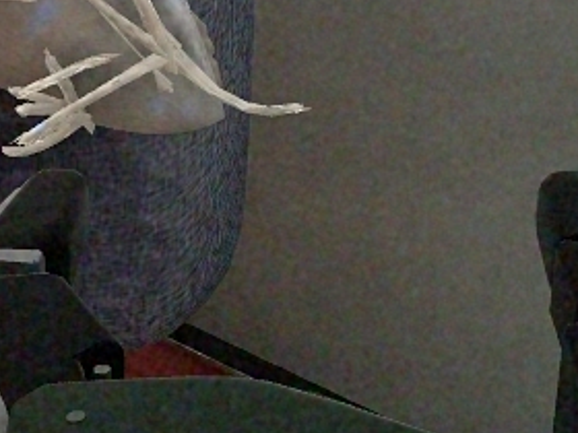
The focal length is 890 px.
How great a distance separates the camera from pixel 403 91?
0.752 metres

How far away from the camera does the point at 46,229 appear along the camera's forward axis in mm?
153

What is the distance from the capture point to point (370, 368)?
2.638ft

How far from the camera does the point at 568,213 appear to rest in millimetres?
161

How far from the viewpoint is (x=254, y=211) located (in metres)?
0.819

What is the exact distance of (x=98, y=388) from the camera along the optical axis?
105 millimetres

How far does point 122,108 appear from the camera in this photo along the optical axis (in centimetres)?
28.1

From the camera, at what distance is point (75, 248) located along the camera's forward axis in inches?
6.45
